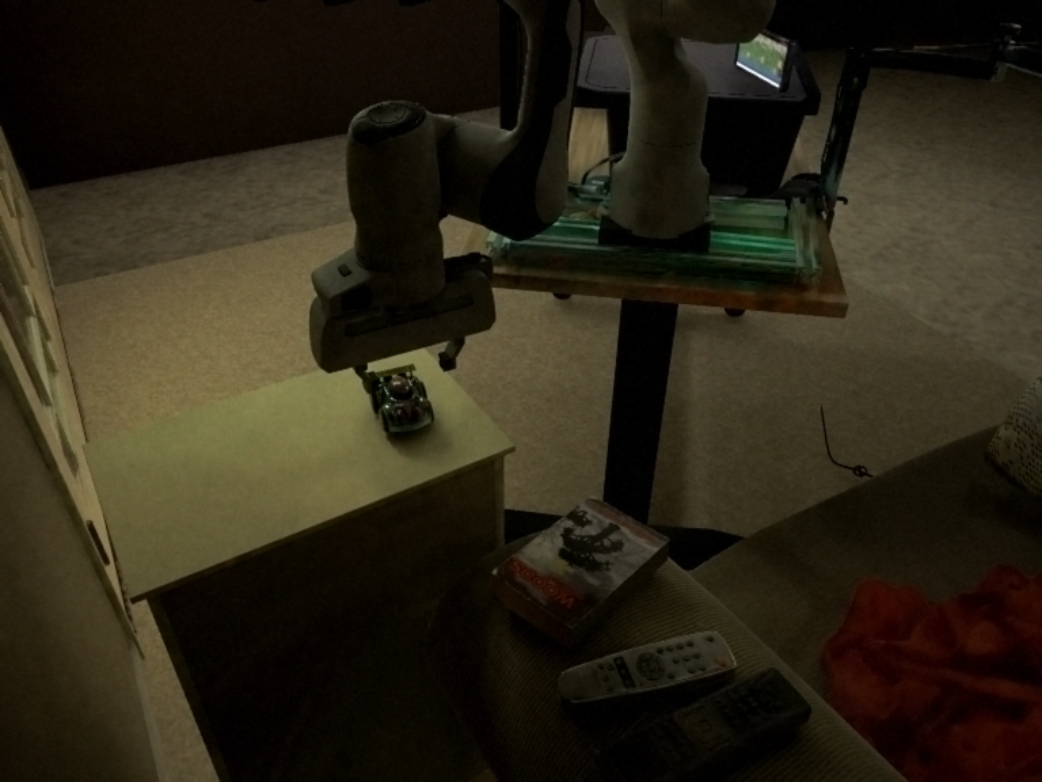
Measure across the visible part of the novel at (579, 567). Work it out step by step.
Real size ~ 11.1 cm
Endpoints: (545, 530), (615, 605)
Size in pixels = sqrt((615 - 545)**2 + (605 - 530)**2) = 103 px
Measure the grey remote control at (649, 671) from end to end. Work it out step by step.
Real size ~ 17.1 cm
Endpoints: (557, 695), (732, 651)
Size in pixels = sqrt((732 - 557)**2 + (695 - 651)**2) = 180 px
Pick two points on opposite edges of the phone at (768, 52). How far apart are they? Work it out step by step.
Real size ~ 8.6 cm
Endpoints: (756, 78), (778, 33)
Size in pixels = sqrt((778 - 756)**2 + (78 - 33)**2) = 50 px
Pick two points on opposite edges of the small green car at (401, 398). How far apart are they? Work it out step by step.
Real size ~ 6.5 cm
Endpoints: (371, 406), (425, 393)
Size in pixels = sqrt((425 - 371)**2 + (406 - 393)**2) = 56 px
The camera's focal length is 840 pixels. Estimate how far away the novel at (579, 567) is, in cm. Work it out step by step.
Distance = focal length * real size / size in pixels = 840 * 11.1 / 103 = 90.5 cm
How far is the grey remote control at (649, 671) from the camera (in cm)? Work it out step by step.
Distance = focal length * real size / size in pixels = 840 * 17.1 / 180 = 79.8 cm
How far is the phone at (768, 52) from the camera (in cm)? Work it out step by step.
Distance = focal length * real size / size in pixels = 840 * 8.6 / 50 = 144.5 cm
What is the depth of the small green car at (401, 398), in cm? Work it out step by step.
Distance = focal length * real size / size in pixels = 840 * 6.5 / 56 = 97.5 cm
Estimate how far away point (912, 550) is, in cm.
127.9
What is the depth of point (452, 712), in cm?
119.7
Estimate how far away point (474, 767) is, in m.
1.318
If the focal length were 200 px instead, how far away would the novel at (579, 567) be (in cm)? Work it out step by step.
Distance = focal length * real size / size in pixels = 200 * 11.1 / 103 = 21.6 cm
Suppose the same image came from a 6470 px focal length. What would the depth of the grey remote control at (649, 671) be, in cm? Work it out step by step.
Distance = focal length * real size / size in pixels = 6470 * 17.1 / 180 = 614.7 cm
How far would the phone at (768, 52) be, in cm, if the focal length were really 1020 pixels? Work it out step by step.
Distance = focal length * real size / size in pixels = 1020 * 8.6 / 50 = 175.4 cm
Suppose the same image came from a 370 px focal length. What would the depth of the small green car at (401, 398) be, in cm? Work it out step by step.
Distance = focal length * real size / size in pixels = 370 * 6.5 / 56 = 42.9 cm
